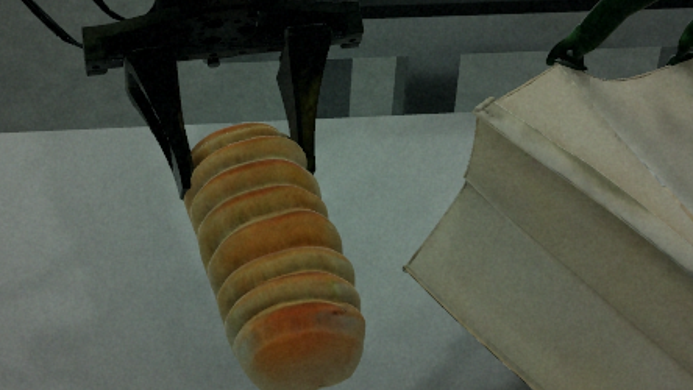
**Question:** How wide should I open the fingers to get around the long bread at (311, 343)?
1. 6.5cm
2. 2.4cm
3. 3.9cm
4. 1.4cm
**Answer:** 1

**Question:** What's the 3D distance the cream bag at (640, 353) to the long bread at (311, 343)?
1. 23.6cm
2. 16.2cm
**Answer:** 2

